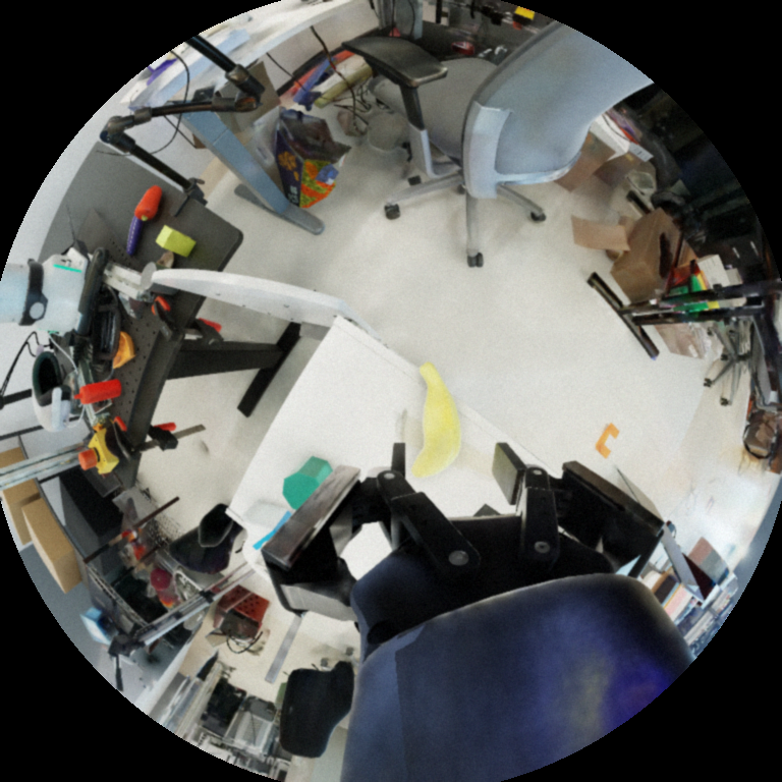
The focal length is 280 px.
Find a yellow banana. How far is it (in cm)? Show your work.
Location: (447, 442)
Endpoints: (434, 474), (442, 380)
Apparent size = sqrt((442 - 434)^2 + (474 - 380)^2) = 94 px
True size ≈ 7.7 cm
Depth = focal length * true size / apparent size = 280 * 7.7 / 94 = 22.9 cm
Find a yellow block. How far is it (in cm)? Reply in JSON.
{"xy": [169, 234], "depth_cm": 27.6}
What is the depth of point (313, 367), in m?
0.240
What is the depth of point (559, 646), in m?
0.021
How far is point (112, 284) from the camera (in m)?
0.299
